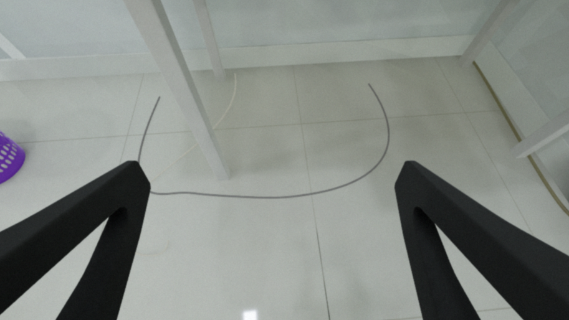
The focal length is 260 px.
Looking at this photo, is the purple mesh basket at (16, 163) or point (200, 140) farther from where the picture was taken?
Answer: the purple mesh basket at (16, 163)
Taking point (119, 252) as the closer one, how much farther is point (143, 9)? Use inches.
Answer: 10.2 inches
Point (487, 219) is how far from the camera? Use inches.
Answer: 2.3 inches
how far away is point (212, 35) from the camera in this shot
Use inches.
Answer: 33.1 inches
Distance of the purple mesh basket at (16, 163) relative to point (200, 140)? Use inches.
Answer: 26.6 inches
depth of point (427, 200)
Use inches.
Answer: 2.9 inches
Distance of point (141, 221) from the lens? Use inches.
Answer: 3.6 inches
